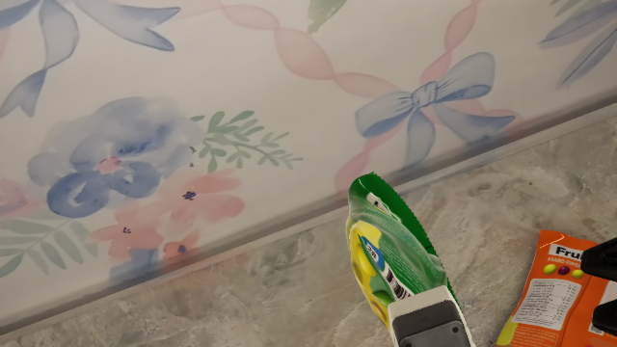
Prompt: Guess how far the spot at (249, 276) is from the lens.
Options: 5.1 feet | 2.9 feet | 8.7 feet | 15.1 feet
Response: 5.1 feet

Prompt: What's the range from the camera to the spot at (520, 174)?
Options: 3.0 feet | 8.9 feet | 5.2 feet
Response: 5.2 feet

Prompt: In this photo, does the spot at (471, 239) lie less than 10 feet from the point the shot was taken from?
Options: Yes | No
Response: Yes

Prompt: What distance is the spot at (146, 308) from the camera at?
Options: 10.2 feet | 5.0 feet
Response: 5.0 feet

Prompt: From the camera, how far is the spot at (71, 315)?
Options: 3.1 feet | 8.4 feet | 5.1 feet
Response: 5.1 feet

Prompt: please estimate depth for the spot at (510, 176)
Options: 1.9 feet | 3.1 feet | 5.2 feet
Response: 5.2 feet

